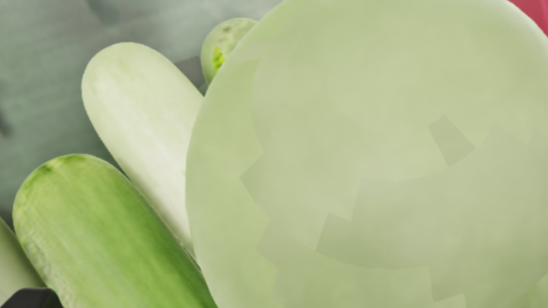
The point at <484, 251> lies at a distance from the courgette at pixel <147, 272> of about 372 mm.
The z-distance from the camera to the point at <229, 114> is 94 mm.
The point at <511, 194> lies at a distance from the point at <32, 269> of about 416 mm.
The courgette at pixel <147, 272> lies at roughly 438 mm from the camera.
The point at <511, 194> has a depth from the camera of 82 mm.
